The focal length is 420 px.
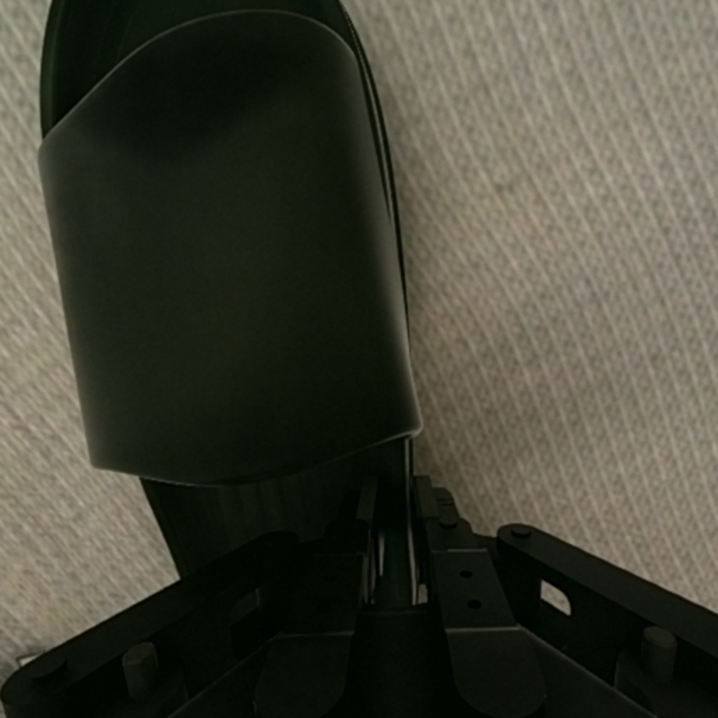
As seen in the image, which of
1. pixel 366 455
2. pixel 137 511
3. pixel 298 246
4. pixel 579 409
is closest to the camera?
pixel 298 246

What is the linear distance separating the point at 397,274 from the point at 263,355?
0.195ft

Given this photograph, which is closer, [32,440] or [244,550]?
[244,550]

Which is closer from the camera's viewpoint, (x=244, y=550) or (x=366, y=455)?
(x=244, y=550)

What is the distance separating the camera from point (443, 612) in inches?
2.56

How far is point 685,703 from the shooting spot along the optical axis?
0.181ft

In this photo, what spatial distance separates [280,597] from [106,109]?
120mm

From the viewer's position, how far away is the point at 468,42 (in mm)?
173

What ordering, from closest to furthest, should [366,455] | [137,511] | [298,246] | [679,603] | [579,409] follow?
[679,603] → [298,246] → [366,455] → [579,409] → [137,511]

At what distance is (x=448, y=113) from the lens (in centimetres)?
17.5

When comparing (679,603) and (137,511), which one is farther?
(137,511)

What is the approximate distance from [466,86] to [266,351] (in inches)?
5.62

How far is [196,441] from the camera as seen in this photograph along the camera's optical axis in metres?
0.089

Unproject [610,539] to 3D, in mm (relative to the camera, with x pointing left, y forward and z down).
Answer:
(-121, 180, 87)

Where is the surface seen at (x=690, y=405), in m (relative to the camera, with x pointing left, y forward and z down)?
(-0.149, 0.173, 0.021)

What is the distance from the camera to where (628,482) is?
0.582ft

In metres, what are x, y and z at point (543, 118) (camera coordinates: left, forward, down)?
(-0.072, 0.172, -0.090)

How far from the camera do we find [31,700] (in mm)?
61

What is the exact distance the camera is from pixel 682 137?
0.549ft

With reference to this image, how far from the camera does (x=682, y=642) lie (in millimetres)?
60

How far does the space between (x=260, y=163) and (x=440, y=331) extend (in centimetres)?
10.2
